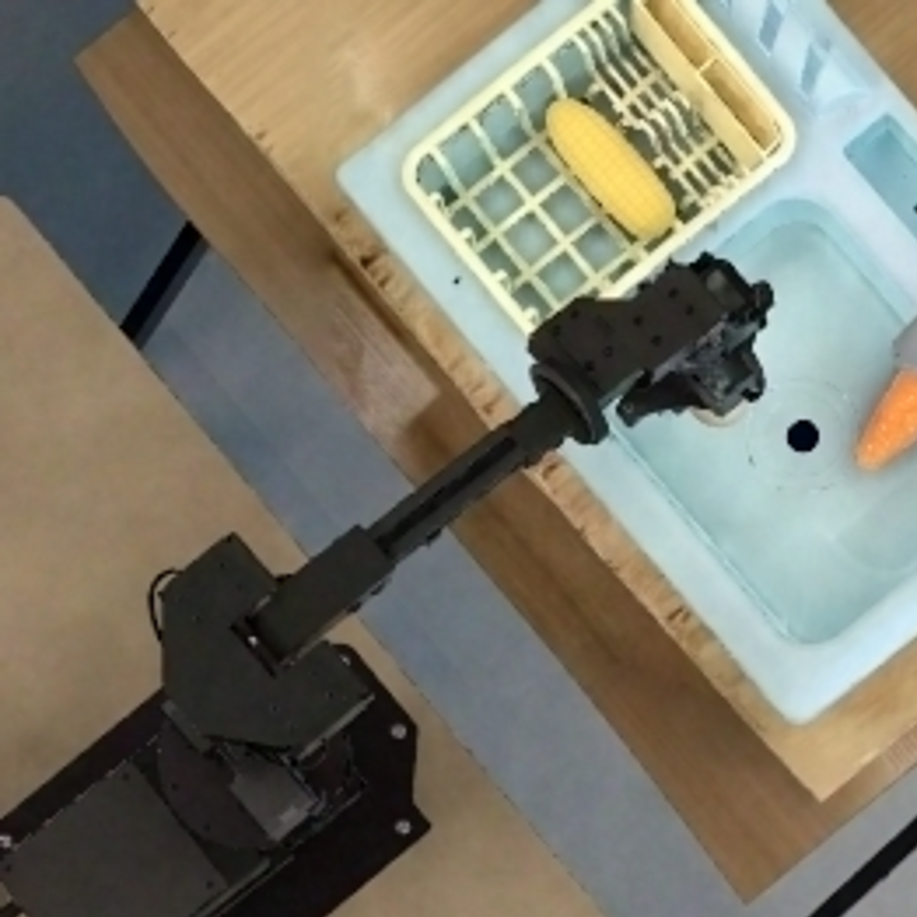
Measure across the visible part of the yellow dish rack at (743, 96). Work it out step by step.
Real size: about 18.4 cm
Edges: (465, 262), (733, 45)
Apparent size = sqrt((733 - 465)^2 + (262 - 45)^2) = 345 px
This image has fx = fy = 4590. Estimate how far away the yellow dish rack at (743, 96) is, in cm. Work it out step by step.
Distance from the camera = focal length * real size / apparent size = 4590 * 18.4 / 345 = 244.8 cm
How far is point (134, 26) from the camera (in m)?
2.558
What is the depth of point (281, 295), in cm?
254.1
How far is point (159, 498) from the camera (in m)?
2.584
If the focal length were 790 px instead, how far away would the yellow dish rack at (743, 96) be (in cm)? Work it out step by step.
Distance from the camera = focal length * real size / apparent size = 790 * 18.4 / 345 = 42.1 cm
